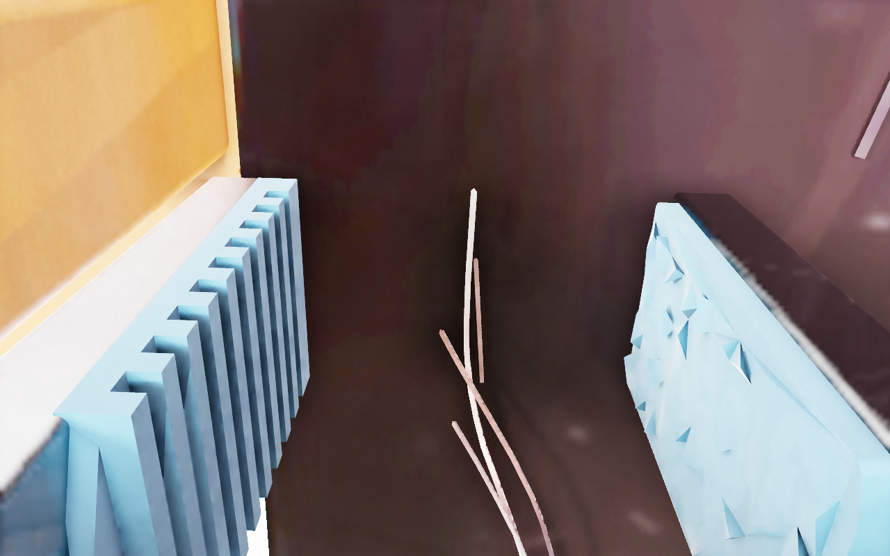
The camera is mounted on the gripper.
Is the spot at pixel x=154, y=176 less than 60 cm away from the gripper tips or not? Return a boolean.
Answer: true
Question for the scene: gripper goes 10 cm ahead in its facing direction — is the spot at pixel x=78, y=182 still beyond it? Return a boolean.
Answer: true
What forward advance puts the fingertips level with the spot at pixel x=47, y=87?
Answer: Moving straight along its axis, the tool tip reaches the level of the spot at pixel x=47, y=87 after 24.3 cm.
Should you shift left or right to be lined up with the spot at pixel x=47, y=87?
Answer: Relative to the end effector, the spot at pixel x=47, y=87 falls on the left.
